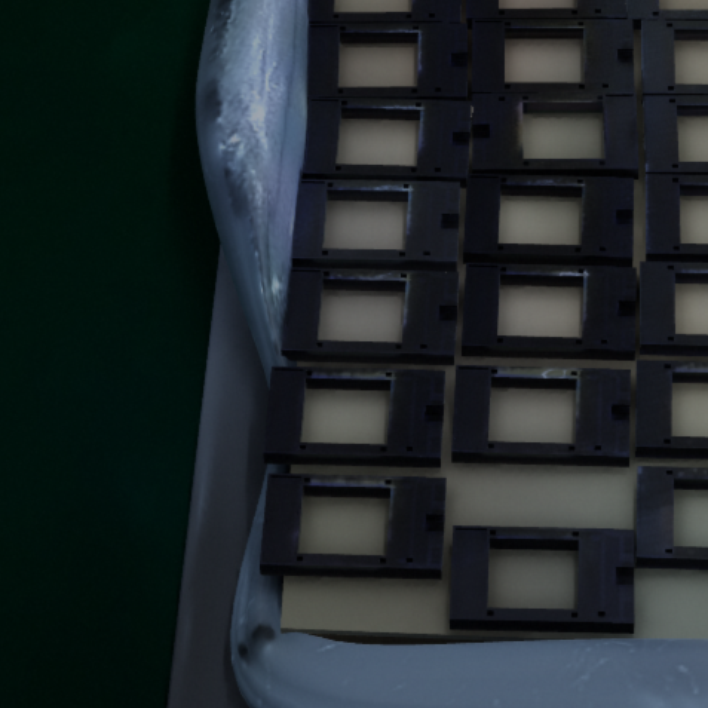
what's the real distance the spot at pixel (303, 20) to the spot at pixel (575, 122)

0.5 feet.

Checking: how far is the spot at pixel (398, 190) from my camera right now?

6.0 feet.

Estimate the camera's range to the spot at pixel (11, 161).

6.2 feet.

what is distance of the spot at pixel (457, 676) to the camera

5.3 feet.

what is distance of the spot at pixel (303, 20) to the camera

6.2 feet.

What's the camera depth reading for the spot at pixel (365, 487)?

5.6 feet.

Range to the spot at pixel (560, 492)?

5.6 feet.

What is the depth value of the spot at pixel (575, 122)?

6.1 feet.

